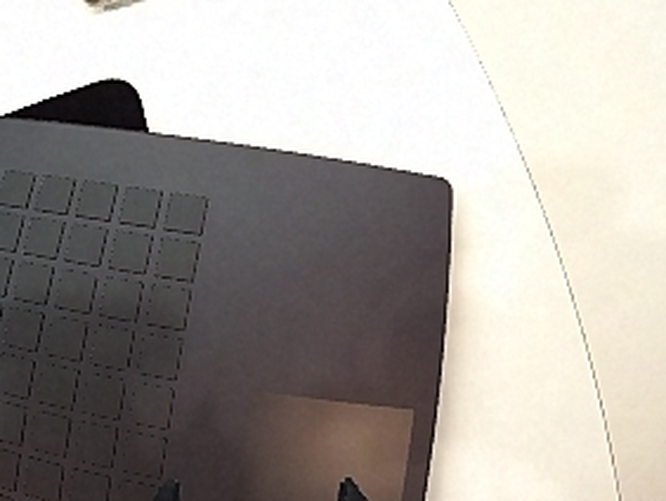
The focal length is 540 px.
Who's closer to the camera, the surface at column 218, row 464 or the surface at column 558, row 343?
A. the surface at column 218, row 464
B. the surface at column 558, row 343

A.

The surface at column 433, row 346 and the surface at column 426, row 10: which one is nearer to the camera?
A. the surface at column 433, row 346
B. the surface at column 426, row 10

A.

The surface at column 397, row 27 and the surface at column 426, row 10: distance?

24 mm

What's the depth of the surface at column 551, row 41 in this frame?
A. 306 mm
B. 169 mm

A.

